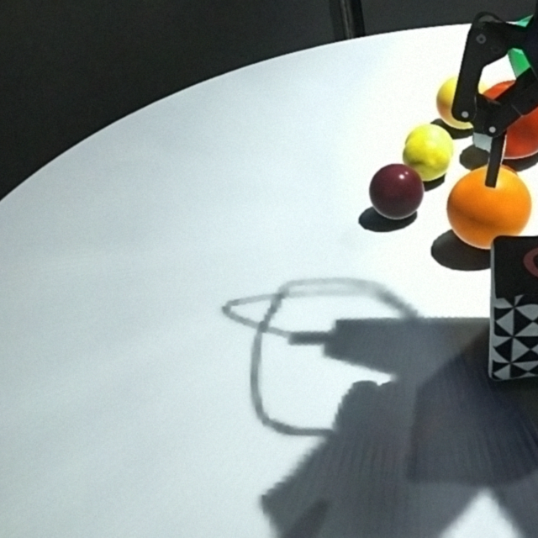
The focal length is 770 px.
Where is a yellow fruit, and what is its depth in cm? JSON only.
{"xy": [429, 145], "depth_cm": 74.4}
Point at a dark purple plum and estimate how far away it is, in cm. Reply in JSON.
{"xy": [407, 186], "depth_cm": 69.7}
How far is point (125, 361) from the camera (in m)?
0.626
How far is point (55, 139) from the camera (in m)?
1.134
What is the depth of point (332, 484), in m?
0.498
